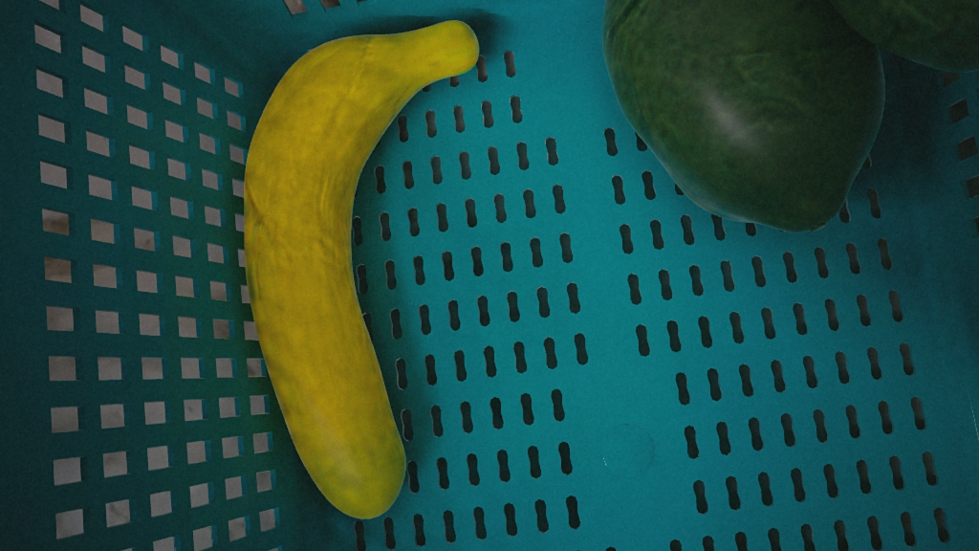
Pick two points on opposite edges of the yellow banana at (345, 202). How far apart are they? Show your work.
Physical size ≈ 12.1 cm
Endpoints: (301, 458), (375, 34)
Size in pixels = √((375 - 301)² + (458 - 34)²) = 430 px
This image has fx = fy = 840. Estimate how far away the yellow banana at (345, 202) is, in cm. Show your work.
Depth = focal length · physical size / size in pixels = 840 · 12.1 / 430 = 23.6 cm
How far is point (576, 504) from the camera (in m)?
0.246
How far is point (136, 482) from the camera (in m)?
0.190
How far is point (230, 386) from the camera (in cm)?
22.8
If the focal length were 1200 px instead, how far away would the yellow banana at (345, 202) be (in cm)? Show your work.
Depth = focal length · physical size / size in pixels = 1200 · 12.1 / 430 = 33.8 cm
